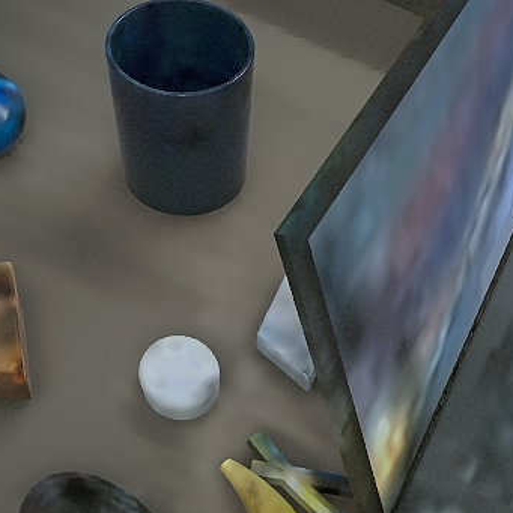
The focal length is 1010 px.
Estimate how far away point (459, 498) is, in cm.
52.9
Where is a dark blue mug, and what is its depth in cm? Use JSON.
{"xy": [208, 113], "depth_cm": 56.0}
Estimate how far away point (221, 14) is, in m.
0.582
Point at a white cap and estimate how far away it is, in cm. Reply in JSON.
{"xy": [178, 376], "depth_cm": 54.7}
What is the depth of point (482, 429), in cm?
55.1
